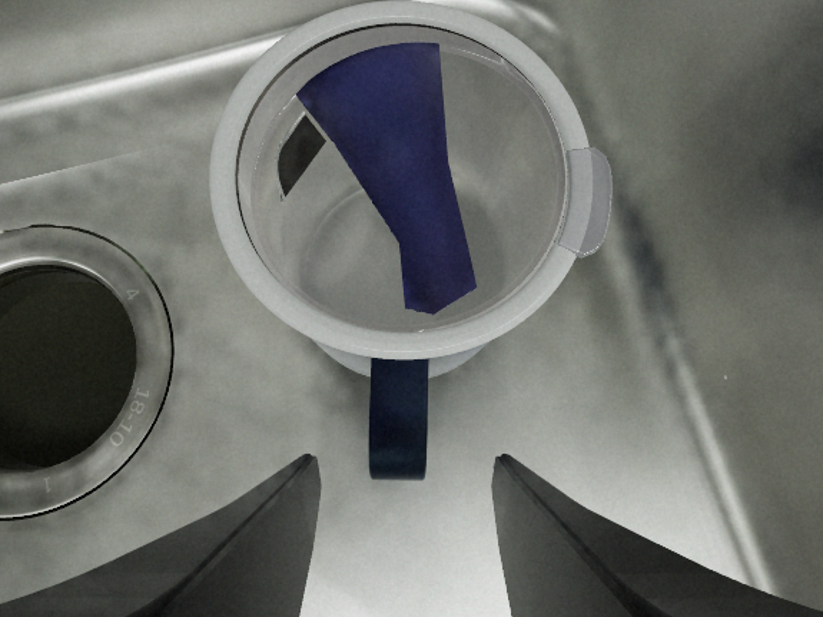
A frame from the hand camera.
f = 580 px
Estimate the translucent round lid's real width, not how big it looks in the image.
9.0 cm
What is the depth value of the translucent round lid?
14.5 cm
